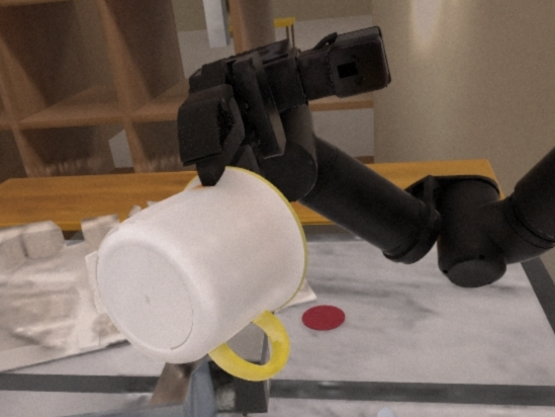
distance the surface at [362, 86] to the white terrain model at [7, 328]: 1.024 meters
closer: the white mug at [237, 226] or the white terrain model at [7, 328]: The white mug
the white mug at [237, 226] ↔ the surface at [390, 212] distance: 0.349 meters
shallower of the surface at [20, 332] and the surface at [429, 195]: The surface at [429, 195]
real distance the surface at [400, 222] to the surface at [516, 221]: 0.124 meters
